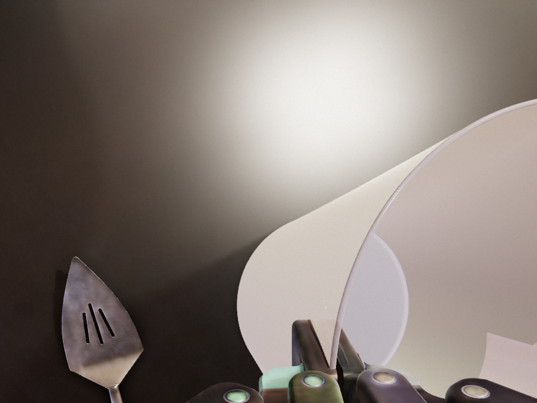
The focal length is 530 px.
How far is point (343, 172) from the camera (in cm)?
48.6
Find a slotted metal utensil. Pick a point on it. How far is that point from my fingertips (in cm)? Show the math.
Where the fingertips would meet: pixel (314, 344), depth ≈ 16.9 cm
Slotted metal utensil: pixel (101, 356), depth ≈ 45.0 cm
Ahead = object depth - fingertip depth = 45.0 - 16.9 = 28.1 cm
Right of the fingertips ≈ -13.6 cm
Down from the fingertips ≈ 7.1 cm
Total distance = sqrt(ahead^2 + right^2 + down^2) = sqrt(28.1^2 + (-13.6)^2 + 7.1^2) = 32.0 cm
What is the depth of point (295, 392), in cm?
11.7
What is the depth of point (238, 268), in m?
0.472
